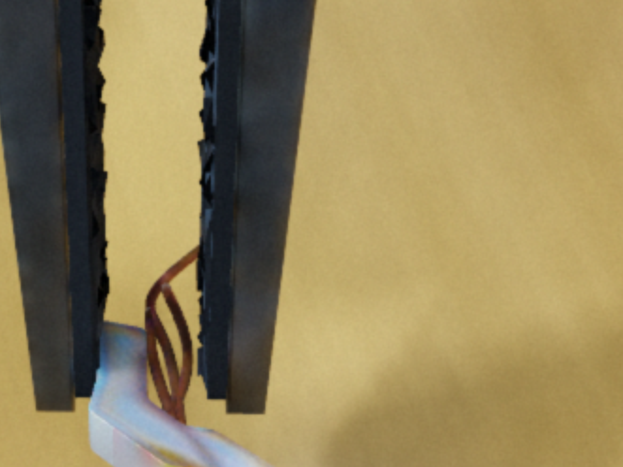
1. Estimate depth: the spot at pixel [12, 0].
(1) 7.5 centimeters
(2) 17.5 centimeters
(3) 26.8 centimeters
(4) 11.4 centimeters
(4) 11.4 centimeters
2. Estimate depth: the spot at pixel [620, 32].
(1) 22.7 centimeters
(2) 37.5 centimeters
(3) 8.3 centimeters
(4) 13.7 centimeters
(1) 22.7 centimeters
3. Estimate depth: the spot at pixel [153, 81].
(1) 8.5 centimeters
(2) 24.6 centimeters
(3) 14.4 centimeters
(2) 24.6 centimeters
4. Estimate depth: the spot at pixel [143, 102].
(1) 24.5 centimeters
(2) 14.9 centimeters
(1) 24.5 centimeters
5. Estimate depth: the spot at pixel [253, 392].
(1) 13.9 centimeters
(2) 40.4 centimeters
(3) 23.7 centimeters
(1) 13.9 centimeters
